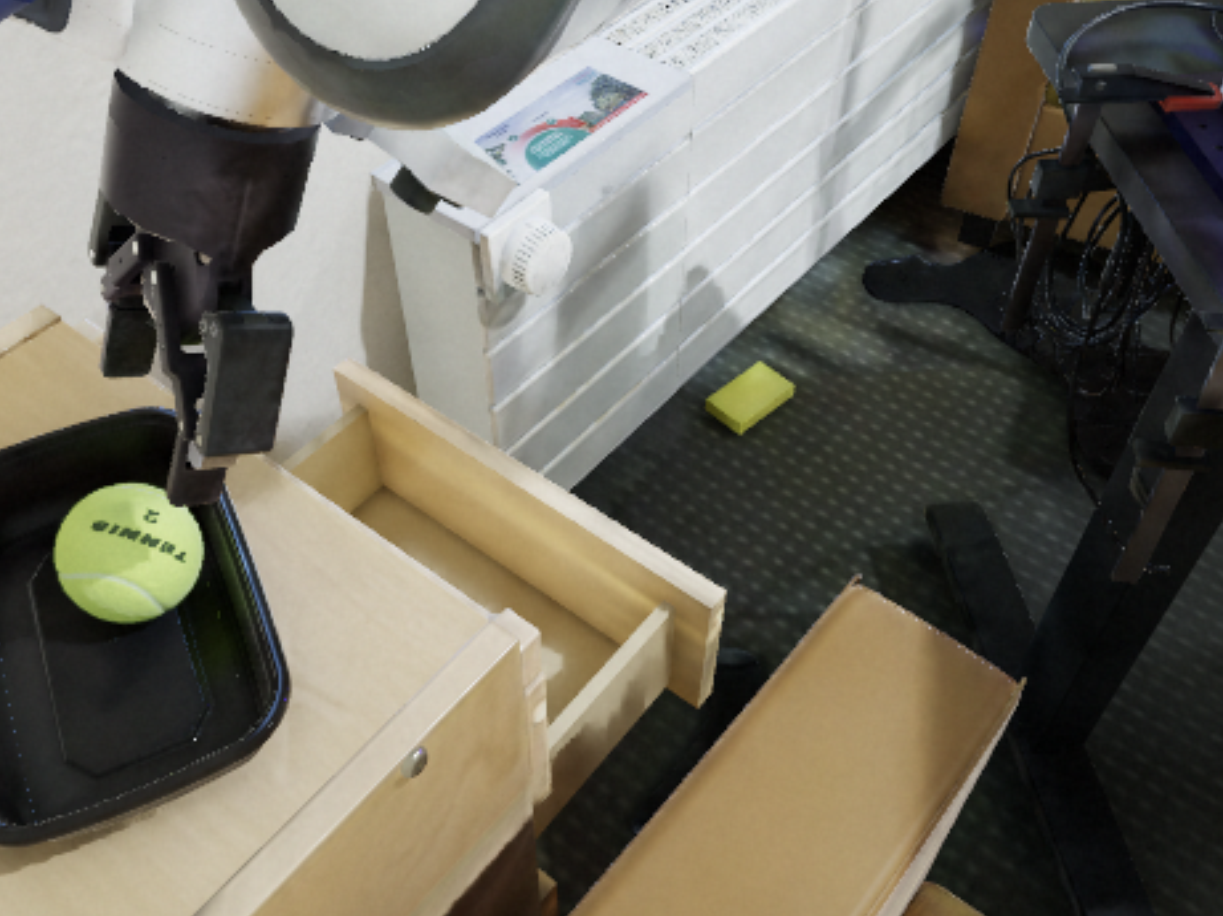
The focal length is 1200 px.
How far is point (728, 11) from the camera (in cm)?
122.4
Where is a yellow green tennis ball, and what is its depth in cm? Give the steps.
Pixel: (112, 556)
Edge pixels: (128, 480), (128, 623)
Apparent span = 623 − 480 = 143 px
Actual span ≈ 6.7 cm
Depth = focal length × actual span / apparent span = 1200 × 6.7 / 143 = 56.2 cm
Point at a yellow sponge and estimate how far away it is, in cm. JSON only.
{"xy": [754, 386], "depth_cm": 168.9}
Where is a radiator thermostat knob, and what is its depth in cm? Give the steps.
Pixel: (545, 266)
Edge pixels: (519, 289), (551, 224)
Apparent span = √((551 − 519)² + (289 − 224)²) = 72 px
Actual span ≈ 6.1 cm
Depth = focal length × actual span / apparent span = 1200 × 6.1 / 72 = 101.7 cm
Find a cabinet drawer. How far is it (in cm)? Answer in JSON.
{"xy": [537, 699], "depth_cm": 65.0}
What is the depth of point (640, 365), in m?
1.361
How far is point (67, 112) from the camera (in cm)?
79.3
